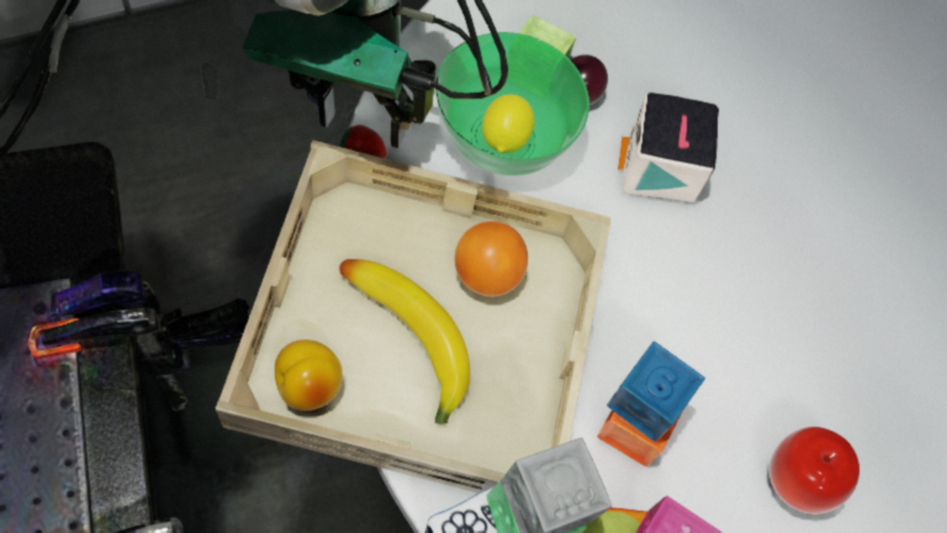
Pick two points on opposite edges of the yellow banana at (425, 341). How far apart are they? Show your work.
Actual size ≈ 15.4 cm
Endpoints: (374, 261), (462, 399)
Size in the image = √((462 - 374)² + (399 - 261)²) = 164 px
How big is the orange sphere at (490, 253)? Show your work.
Actual size ≈ 7.0 cm
Endpoints: (490, 221), (490, 295)
Size in the image = 295 - 221 = 74 px
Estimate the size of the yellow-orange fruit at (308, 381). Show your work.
Actual size ≈ 6.2 cm
Endpoints: (308, 339), (308, 410)
Size in the image = 410 - 339 = 71 px
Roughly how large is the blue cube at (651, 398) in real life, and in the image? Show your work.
Actual size ≈ 7.4 cm
Endpoints: (632, 424), (680, 359)
Size in the image = √((680 - 632)² + (424 - 359)²) = 81 px
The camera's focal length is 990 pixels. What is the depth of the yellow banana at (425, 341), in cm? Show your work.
Depth = focal length × actual size / size in the image = 990 × 15.4 / 164 = 93.0 cm
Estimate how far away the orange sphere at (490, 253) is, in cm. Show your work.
Depth = focal length × actual size / size in the image = 990 × 7.0 / 74 = 93.6 cm
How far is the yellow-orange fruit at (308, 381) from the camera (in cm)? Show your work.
Depth = focal length × actual size / size in the image = 990 × 6.2 / 71 = 86.5 cm
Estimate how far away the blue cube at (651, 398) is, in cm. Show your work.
Depth = focal length × actual size / size in the image = 990 × 7.4 / 81 = 90.4 cm
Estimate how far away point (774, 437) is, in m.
0.939
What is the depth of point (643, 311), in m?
0.981
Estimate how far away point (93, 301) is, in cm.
82.3
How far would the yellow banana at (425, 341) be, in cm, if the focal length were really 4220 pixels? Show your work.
Depth = focal length × actual size / size in the image = 4220 × 15.4 / 164 = 396.3 cm
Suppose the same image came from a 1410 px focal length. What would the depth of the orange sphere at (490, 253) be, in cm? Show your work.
Depth = focal length × actual size / size in the image = 1410 × 7.0 / 74 = 133.4 cm
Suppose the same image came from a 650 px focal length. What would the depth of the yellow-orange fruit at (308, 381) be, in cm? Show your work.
Depth = focal length × actual size / size in the image = 650 × 6.2 / 71 = 56.8 cm
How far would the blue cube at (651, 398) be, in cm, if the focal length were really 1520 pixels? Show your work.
Depth = focal length × actual size / size in the image = 1520 × 7.4 / 81 = 138.9 cm
